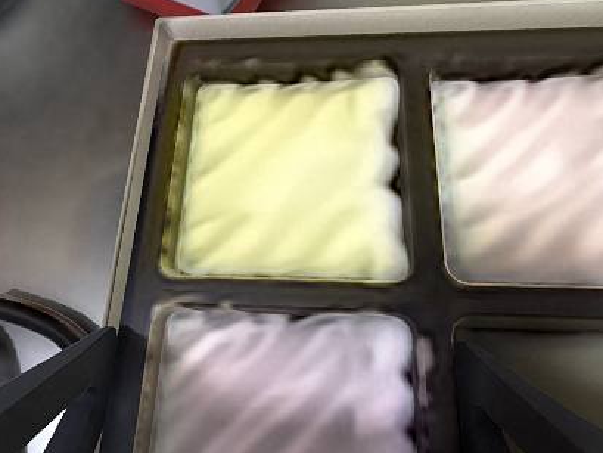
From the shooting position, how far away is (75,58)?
18.7 centimetres

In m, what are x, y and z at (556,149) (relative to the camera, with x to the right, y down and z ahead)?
(0.077, -0.023, 0.130)

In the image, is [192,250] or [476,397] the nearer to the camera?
[476,397]

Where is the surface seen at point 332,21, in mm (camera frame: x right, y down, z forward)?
(10, -67, 137)

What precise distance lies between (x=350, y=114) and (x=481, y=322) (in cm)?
7.3

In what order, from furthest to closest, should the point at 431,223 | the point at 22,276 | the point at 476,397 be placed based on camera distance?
the point at 22,276 > the point at 431,223 > the point at 476,397

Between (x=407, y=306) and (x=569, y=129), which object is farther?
(x=569, y=129)

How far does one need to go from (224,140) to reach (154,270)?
4.8 centimetres

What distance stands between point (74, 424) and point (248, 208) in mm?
71

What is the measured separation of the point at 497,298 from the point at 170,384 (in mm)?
89

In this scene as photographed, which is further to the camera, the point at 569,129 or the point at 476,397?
the point at 569,129

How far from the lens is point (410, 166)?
12.3cm

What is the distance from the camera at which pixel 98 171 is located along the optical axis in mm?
168

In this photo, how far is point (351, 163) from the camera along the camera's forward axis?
131 mm

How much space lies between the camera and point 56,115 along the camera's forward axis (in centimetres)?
17.7

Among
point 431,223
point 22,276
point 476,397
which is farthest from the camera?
point 22,276

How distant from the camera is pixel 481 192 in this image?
0.414 feet

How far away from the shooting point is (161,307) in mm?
113

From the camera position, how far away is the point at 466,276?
0.389 feet

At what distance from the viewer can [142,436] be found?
105 millimetres

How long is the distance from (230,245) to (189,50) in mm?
70

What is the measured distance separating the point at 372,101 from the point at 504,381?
8.9 cm

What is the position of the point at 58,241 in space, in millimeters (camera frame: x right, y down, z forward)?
(-95, 6, 159)
